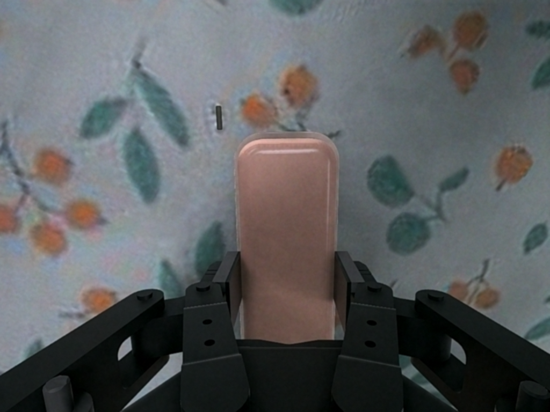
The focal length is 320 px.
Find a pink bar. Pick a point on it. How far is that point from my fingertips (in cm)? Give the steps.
Where the fingertips would meet: at (287, 274), depth ~ 15.3 cm
Pink bar: at (292, 229), depth ~ 14.0 cm
Forward = object depth - fingertip depth = 14.0 - 15.3 = -1.3 cm
Right of the fingertips ~ 0.2 cm
Down from the fingertips ~ -2.2 cm
Total distance = sqrt(forward**2 + right**2 + down**2) = sqrt((-1.3)**2 + 0.2**2 + (-2.2)**2) = 2.6 cm
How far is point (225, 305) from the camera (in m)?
0.09
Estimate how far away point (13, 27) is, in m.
0.16
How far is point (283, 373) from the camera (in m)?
0.07
